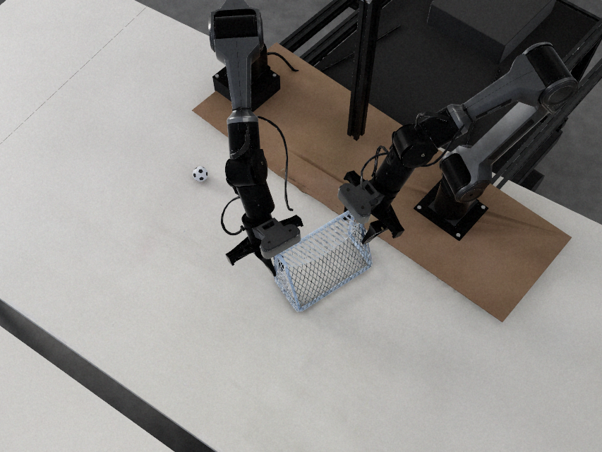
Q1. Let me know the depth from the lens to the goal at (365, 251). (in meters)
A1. 1.36

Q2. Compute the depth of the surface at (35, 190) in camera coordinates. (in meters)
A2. 1.50

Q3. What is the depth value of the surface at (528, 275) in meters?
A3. 1.38

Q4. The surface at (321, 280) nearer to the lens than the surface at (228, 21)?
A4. No.

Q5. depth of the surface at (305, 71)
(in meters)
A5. 1.66

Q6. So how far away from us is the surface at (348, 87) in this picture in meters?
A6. 1.68

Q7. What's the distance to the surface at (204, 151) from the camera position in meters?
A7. 1.55

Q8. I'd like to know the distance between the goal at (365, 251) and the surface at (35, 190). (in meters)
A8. 0.77

